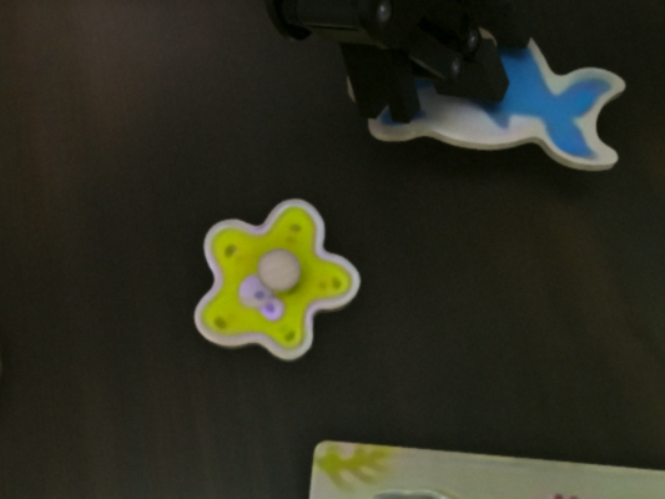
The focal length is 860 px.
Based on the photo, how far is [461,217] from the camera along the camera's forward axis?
0.27 metres

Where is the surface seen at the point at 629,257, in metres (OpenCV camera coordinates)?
(0.090, 0.002, 0.263)

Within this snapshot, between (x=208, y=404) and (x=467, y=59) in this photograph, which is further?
(x=208, y=404)

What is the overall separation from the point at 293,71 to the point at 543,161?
86 millimetres

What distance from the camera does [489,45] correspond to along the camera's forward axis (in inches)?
8.47

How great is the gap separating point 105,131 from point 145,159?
17mm

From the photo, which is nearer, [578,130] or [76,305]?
[578,130]

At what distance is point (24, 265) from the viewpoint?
261 mm

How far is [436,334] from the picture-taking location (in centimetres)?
25.5

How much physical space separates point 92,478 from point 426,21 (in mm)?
152

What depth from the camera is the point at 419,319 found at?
256mm

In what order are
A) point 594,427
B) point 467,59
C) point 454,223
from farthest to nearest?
point 454,223
point 594,427
point 467,59

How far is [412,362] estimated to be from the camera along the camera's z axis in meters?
0.25

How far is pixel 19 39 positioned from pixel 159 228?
86 mm

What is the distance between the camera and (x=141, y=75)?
28.4 centimetres

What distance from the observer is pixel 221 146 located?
0.28 metres

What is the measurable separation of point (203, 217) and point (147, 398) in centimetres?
5.8

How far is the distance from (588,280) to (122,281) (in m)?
0.14

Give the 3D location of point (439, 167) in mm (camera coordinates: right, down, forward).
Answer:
(34, -26, 273)

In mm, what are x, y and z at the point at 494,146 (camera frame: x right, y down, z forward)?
(44, -28, 235)

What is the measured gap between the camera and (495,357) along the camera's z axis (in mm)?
253

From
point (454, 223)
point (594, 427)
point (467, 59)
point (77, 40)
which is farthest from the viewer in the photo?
point (77, 40)

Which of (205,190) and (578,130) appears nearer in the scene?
(578,130)
